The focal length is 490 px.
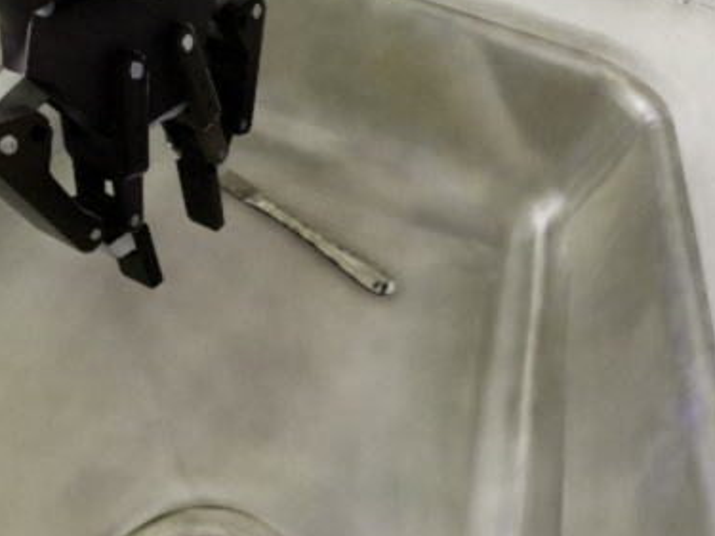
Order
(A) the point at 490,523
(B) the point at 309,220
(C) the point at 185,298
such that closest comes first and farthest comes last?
(A) the point at 490,523, (C) the point at 185,298, (B) the point at 309,220

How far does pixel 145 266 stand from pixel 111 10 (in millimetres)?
101

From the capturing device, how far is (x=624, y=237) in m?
0.286

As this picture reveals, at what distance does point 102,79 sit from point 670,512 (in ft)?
0.789

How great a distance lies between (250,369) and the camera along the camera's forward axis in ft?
0.928

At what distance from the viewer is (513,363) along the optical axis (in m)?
0.318

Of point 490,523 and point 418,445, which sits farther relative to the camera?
point 418,445

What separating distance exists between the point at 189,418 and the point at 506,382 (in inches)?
7.48

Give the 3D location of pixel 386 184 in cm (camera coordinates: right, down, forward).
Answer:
(1.9, -6.7, 41.0)

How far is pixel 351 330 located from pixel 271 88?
0.221m

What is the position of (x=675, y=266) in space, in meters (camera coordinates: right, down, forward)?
(0.137, 0.000, 0.235)

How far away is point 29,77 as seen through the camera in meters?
0.135

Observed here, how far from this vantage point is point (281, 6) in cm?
36.3

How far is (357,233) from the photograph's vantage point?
372 millimetres

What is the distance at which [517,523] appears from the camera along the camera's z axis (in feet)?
0.805

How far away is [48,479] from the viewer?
0.218 m

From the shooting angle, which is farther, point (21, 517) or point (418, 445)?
point (418, 445)
